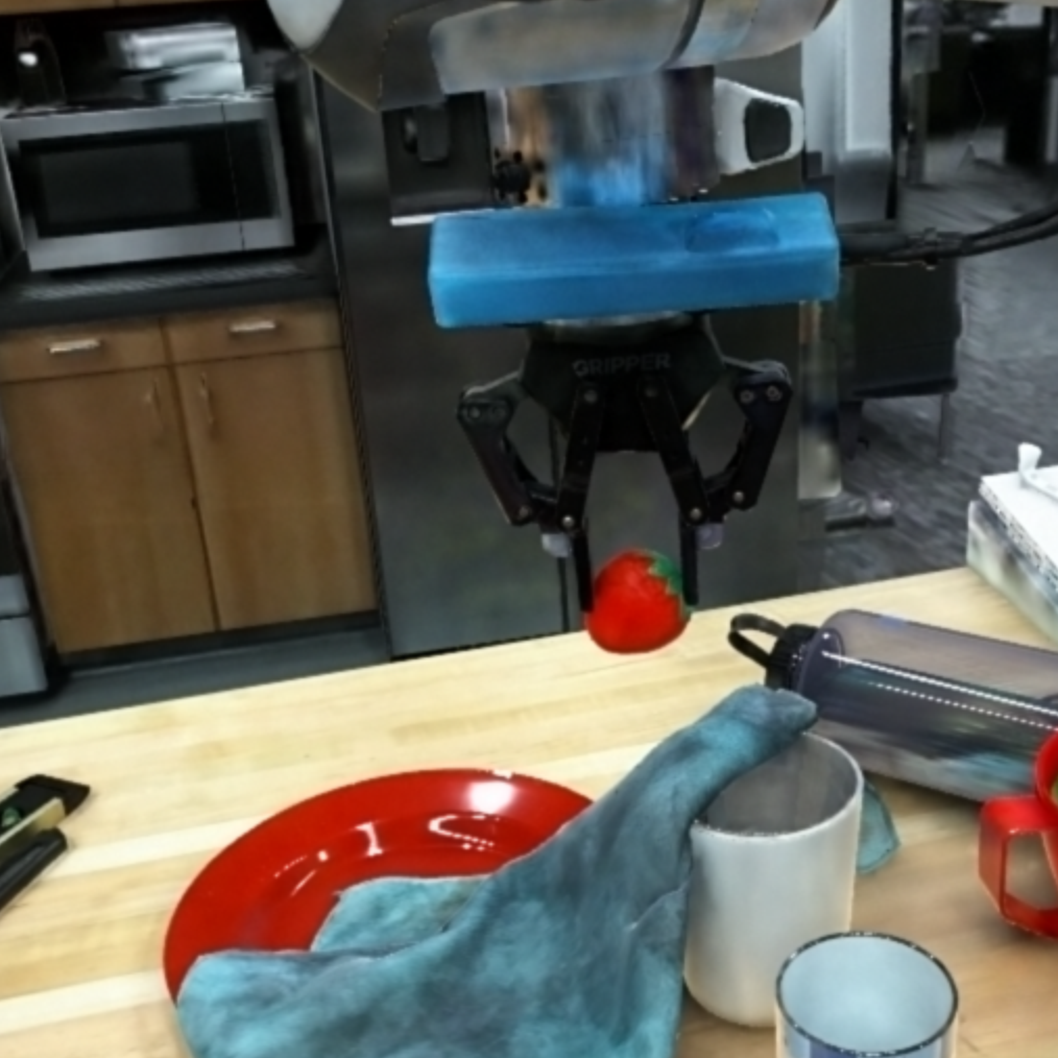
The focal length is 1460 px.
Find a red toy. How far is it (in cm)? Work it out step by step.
Location: (639, 602)
Edges: (584, 619), (682, 587)
Size in the image = √((682 - 584)² + (619 - 587)²) = 103 px
True size ≈ 4.5 cm
Distance = focal length · true size / size in the image = 1460 · 4.5 / 103 = 63.8 cm
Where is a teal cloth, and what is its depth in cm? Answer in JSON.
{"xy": [460, 1052], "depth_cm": 66.9}
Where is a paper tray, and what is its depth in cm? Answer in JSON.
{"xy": [1042, 602], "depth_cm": 104.2}
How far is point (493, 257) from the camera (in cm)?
48.4
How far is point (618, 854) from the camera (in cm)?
69.0
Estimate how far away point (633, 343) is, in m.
0.556
